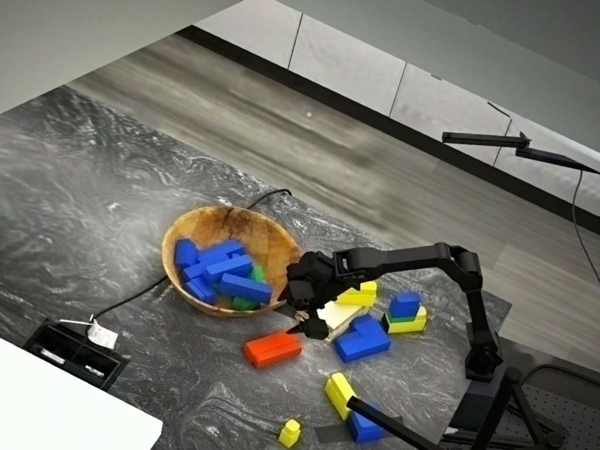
The depth at the red block located at (273, 350) is 13.9ft.
From where the picture was taken, the spot at pixel (371, 329) is about 14.2ft away.
Looking through the camera, the spot at pixel (74, 124) is about 15.3ft away.
The depth of the long blue block located at (231, 283) is 14.1ft.
The actual distance between the long blue block located at (231, 283) and the red block located at (273, 350) is close to 0.6ft.
The camera sees the spot at pixel (212, 367) at a depth of 13.8ft.
